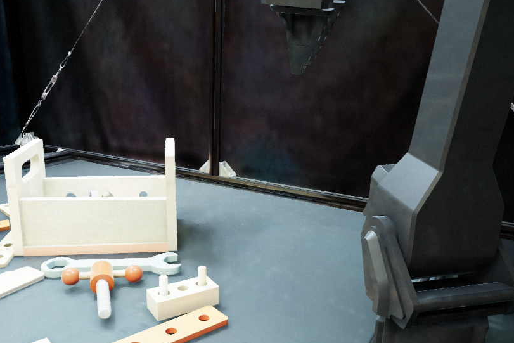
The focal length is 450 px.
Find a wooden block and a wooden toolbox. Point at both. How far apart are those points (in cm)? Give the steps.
Wooden block: pixel (191, 296), depth ≈ 44.8 cm
Wooden toolbox: pixel (86, 232), depth ≈ 57.9 cm
Gap across the image ≈ 15.0 cm
Depth gap = 57.9 − 44.8 = 13.1 cm
Distance = √(gap across the image² + depth gap²) = √(15.0² + 13.1²) = 19.9 cm
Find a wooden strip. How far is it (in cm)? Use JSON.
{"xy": [187, 323], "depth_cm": 42.3}
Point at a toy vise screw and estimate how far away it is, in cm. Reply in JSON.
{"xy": [102, 288], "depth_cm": 46.1}
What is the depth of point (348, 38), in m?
0.71
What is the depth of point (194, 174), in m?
0.92
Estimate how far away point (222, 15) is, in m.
0.81
